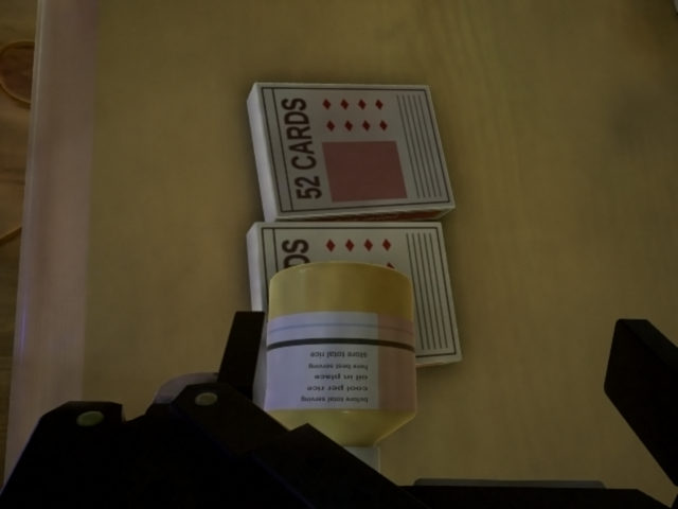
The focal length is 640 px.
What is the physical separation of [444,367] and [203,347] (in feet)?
0.372

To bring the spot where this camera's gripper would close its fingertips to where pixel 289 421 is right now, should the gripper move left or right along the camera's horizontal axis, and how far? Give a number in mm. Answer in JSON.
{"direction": "left", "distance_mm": 42}

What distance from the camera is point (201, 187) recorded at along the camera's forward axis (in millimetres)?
288

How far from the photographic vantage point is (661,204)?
1.255 feet

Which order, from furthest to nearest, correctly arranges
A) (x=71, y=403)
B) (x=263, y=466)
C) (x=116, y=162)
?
(x=116, y=162) → (x=71, y=403) → (x=263, y=466)

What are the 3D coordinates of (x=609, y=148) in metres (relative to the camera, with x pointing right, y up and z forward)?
(0.160, 0.062, 0.380)

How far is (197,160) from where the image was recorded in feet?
0.952

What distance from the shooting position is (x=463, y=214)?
1.089 feet

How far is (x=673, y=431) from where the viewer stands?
0.428 feet

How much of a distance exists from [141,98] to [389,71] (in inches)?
5.07

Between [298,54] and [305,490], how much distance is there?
274 mm

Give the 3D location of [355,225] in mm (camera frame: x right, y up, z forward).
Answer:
(7, 13, 288)

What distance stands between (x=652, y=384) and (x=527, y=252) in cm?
20.4

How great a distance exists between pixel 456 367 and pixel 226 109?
16.4 centimetres

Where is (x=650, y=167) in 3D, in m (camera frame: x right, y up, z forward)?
(0.188, 0.053, 0.388)

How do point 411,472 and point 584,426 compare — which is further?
point 584,426

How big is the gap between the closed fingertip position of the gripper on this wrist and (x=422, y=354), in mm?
113

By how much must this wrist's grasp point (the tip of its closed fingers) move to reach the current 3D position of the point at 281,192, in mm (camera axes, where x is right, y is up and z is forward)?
(-50, 47, 107)

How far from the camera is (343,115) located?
30.1 cm

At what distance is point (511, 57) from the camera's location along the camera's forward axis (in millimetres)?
372

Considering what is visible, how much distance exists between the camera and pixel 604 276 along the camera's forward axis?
1.158ft

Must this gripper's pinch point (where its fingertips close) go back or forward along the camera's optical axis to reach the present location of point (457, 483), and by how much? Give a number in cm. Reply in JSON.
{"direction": "back", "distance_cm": 7.4}

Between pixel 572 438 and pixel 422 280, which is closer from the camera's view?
pixel 422 280

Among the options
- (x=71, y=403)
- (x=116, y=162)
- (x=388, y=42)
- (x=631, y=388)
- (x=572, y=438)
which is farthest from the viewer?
(x=388, y=42)

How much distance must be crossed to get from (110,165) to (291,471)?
0.724 ft

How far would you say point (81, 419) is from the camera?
4.12 inches

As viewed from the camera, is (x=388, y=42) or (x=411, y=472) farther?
(x=388, y=42)
